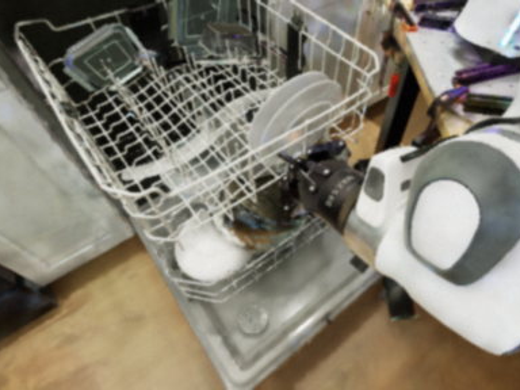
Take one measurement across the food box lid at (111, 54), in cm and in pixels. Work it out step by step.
True span ≈ 16.4 cm
Endpoints: (74, 79), (136, 38)
Apparent span = √((136 − 74)² + (79 − 38)²) = 74 px
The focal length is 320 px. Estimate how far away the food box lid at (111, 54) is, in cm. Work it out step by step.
Depth = focal length × true span / apparent span = 320 × 16.4 / 74 = 70.9 cm
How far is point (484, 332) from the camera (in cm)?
24.4
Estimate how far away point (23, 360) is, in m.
0.962
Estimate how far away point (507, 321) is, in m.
0.230
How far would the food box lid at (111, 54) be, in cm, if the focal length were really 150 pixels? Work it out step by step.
Depth = focal length × true span / apparent span = 150 × 16.4 / 74 = 33.2 cm
